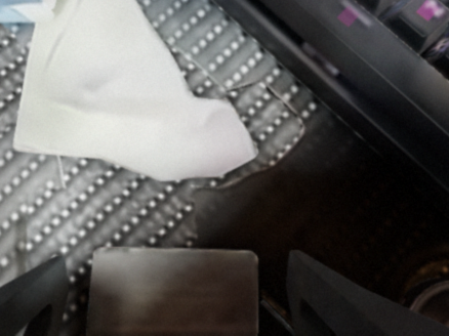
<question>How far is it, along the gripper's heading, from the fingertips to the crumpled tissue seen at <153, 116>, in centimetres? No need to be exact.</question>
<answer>3 cm.</answer>
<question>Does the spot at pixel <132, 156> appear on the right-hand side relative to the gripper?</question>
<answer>Nope.</answer>
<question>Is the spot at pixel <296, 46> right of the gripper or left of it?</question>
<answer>Right.</answer>
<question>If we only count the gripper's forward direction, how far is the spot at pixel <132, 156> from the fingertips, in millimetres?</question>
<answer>26 mm.</answer>
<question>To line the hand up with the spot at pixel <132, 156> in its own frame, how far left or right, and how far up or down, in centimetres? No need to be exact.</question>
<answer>Left by 2 cm, up by 3 cm.</answer>
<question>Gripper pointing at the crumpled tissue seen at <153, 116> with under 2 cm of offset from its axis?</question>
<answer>Nope.</answer>
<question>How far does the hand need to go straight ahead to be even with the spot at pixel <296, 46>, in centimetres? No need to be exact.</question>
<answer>4 cm.</answer>
